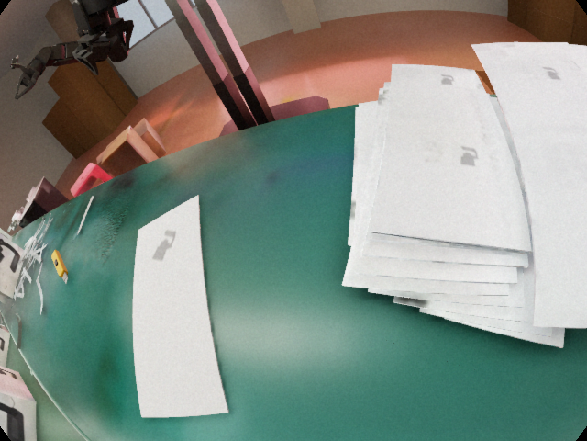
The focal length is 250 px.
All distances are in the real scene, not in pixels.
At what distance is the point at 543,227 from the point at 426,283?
0.058 metres

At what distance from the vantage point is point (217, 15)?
0.599 m

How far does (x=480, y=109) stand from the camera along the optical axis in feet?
0.410

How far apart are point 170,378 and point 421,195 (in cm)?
18.7

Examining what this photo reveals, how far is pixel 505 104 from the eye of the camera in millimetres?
87

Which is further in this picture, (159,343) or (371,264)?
(159,343)

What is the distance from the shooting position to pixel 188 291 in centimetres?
16.0

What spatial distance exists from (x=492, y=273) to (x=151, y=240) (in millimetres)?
253

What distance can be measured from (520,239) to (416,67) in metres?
0.173

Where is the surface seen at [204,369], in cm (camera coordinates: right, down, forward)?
(-5.4, 9.1, 12.5)

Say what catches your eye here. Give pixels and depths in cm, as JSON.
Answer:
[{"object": "white leaflet", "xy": [190, 362], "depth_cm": 13.0}, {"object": "yellow utility knife", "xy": [56, 257], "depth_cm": 26.1}]

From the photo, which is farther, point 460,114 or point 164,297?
point 164,297

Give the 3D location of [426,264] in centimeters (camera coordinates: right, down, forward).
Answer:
(6.1, 2.0, 10.0)

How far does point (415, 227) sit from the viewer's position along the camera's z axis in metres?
0.101

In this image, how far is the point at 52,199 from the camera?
802 millimetres

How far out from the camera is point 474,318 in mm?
86

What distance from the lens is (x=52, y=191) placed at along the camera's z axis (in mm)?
839
